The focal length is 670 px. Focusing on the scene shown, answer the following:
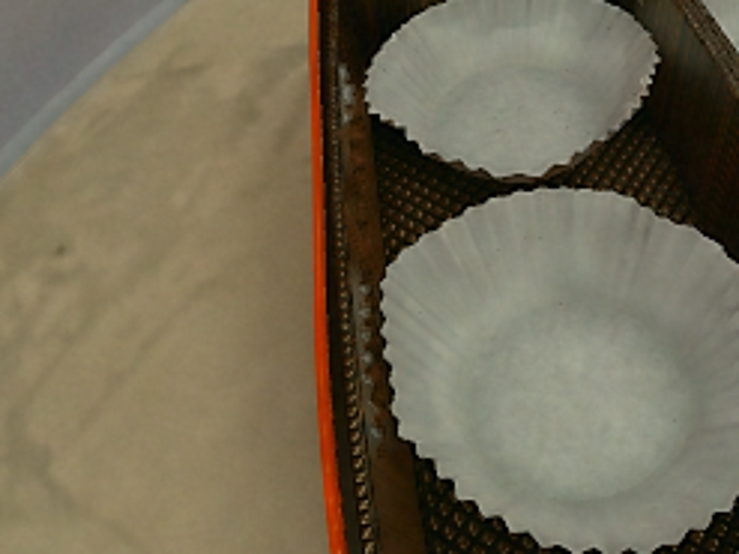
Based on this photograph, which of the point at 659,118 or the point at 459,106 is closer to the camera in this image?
the point at 659,118

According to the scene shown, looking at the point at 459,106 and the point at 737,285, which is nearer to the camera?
the point at 737,285

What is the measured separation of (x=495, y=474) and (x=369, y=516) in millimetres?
51

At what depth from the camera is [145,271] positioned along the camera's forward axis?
0.690 ft

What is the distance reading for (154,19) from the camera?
12.59 inches

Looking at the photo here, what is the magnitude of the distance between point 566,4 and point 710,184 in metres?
0.086

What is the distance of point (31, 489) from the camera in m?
0.176

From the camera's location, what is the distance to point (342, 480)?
0.112 meters

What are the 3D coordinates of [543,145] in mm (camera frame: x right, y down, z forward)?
(53, -41, 200)

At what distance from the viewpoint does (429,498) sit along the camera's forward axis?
0.497ft

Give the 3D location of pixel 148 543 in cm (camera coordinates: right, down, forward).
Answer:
(-6.0, 6.9, 16.2)

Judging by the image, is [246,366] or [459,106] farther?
[459,106]

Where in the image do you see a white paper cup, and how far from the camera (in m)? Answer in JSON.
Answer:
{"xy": [587, 387], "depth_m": 0.155}

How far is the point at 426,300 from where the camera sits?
6.42 inches

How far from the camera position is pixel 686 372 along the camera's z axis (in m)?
0.150

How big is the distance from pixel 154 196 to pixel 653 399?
174 millimetres

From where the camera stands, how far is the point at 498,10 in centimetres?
21.2

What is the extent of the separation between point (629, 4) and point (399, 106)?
0.085 metres
